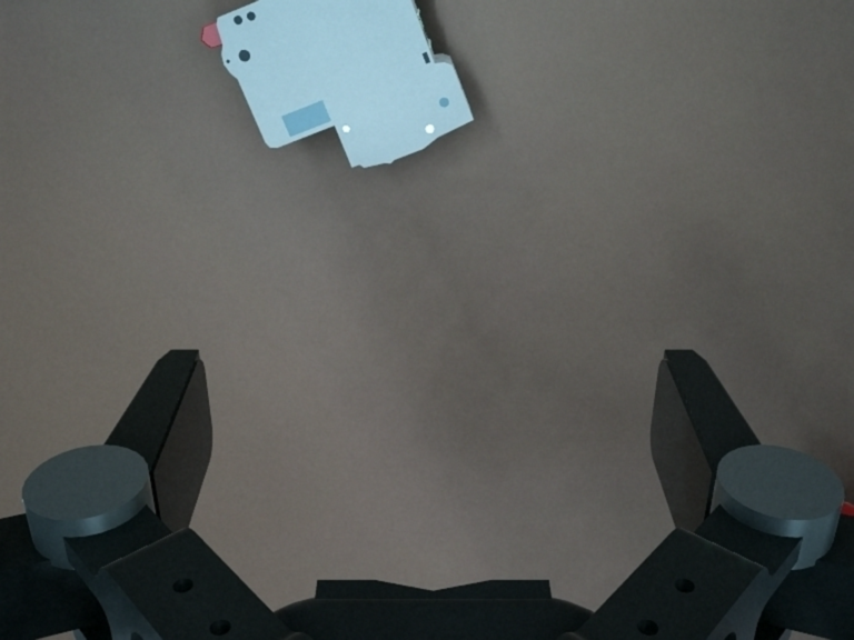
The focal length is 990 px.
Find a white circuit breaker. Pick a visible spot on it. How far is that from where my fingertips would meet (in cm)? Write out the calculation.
Where the fingertips would meet: pixel (431, 364), depth ≈ 20.0 cm
White circuit breaker: pixel (290, 52), depth ≈ 32.0 cm
Forward = object depth - fingertip depth = 32.0 - 20.0 = 12.0 cm
Right of the fingertips ≈ -4.5 cm
Down from the fingertips ≈ -9.6 cm
Distance = sqrt(forward^2 + right^2 + down^2) = sqrt(12.0^2 + (-4.5)^2 + (-9.6)^2) = 16.0 cm
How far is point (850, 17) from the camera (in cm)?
35.0
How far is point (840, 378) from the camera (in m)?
0.396
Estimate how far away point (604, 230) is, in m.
0.376
